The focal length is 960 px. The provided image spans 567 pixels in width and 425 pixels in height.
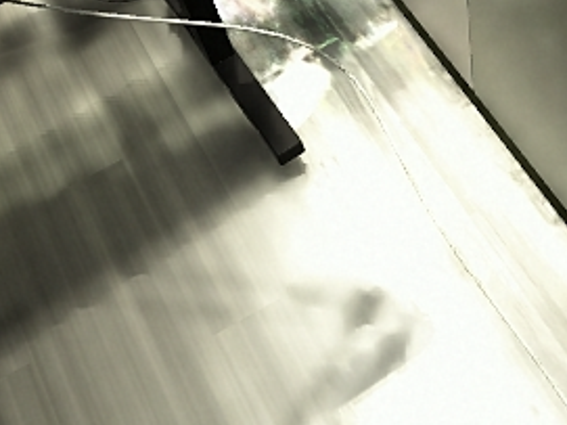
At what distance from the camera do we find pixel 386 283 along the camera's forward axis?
1.758m

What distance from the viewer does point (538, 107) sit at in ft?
5.276

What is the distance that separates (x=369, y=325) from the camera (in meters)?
1.726

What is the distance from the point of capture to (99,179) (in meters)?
1.995

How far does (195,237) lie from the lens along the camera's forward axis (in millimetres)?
1884

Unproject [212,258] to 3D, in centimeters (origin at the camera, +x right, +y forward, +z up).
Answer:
(-13.2, 185.5, -8.7)

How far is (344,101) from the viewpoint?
197.0 centimetres

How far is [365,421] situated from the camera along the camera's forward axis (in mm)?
1644

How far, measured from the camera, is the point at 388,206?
72.20 inches

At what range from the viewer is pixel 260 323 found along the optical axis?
5.809 ft
